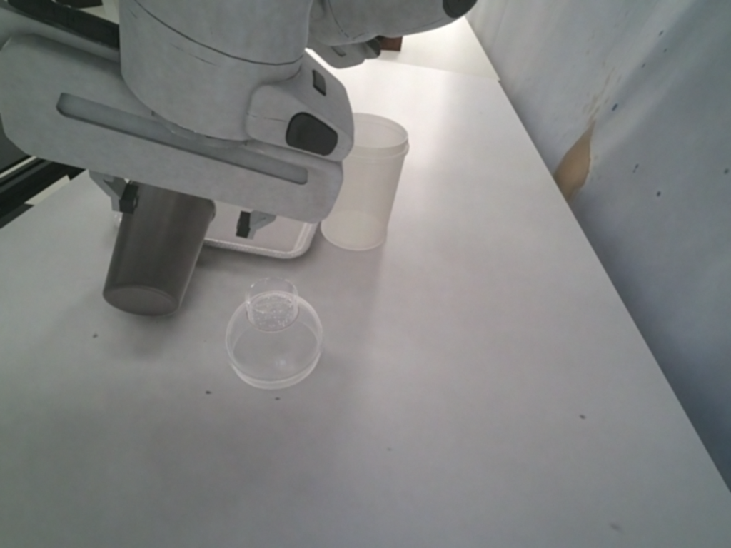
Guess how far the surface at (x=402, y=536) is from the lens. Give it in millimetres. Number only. 245
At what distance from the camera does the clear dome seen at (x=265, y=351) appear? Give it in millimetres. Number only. 283
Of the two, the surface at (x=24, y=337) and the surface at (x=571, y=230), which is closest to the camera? surface at (x=24, y=337)
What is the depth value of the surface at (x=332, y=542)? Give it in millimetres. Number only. 238
